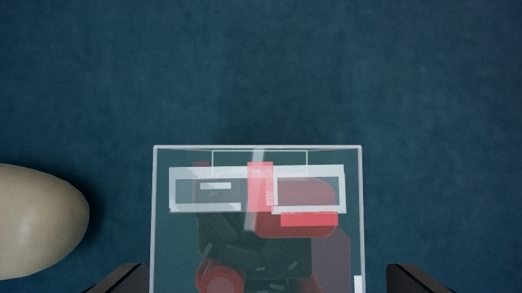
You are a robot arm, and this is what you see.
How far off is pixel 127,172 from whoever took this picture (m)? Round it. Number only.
0.14
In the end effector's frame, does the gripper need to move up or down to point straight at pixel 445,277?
down
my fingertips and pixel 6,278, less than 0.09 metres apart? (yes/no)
no
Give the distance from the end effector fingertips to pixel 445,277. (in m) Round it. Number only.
0.17
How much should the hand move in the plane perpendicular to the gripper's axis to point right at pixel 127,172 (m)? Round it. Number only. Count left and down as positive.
+0.11, -0.03
